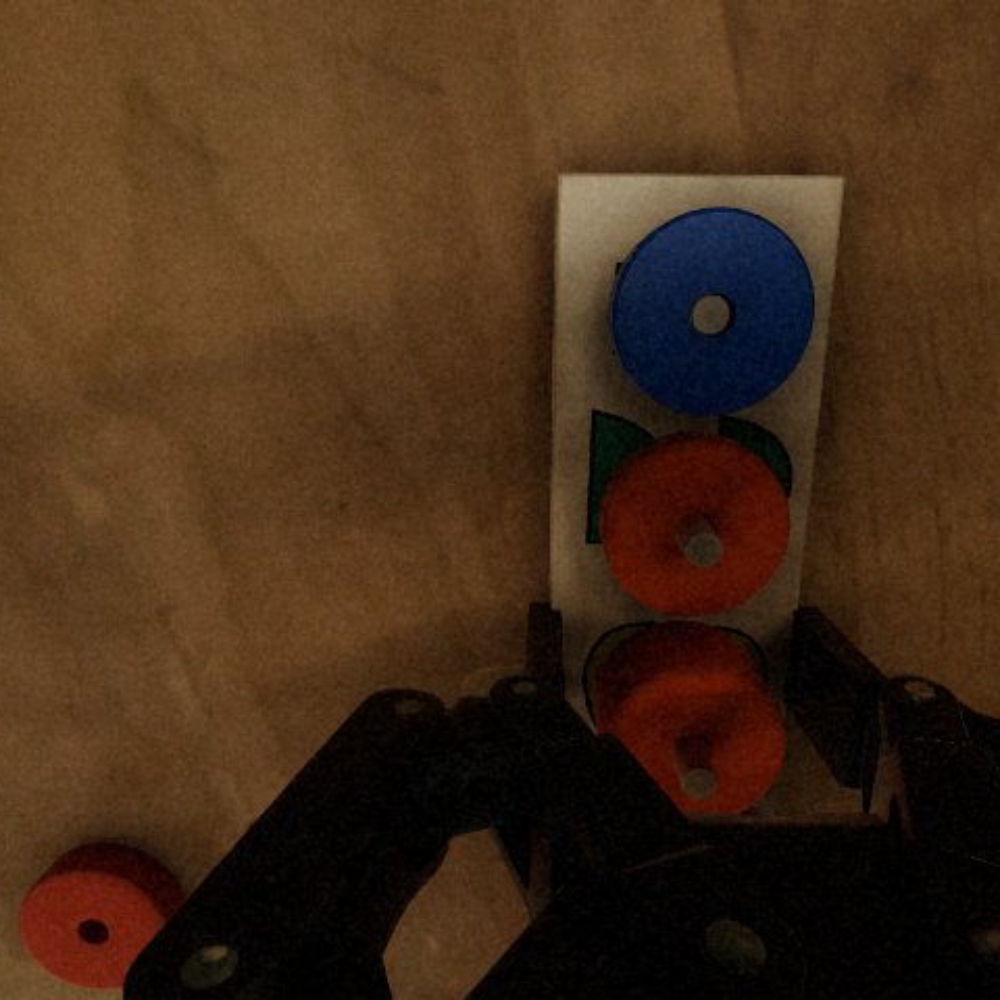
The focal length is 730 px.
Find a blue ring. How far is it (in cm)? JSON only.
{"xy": [757, 294], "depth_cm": 13.0}
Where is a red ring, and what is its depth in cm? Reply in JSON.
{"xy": [628, 655], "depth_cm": 15.0}
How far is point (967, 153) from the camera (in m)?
0.14
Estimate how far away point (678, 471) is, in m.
0.14
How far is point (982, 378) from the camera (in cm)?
15.7
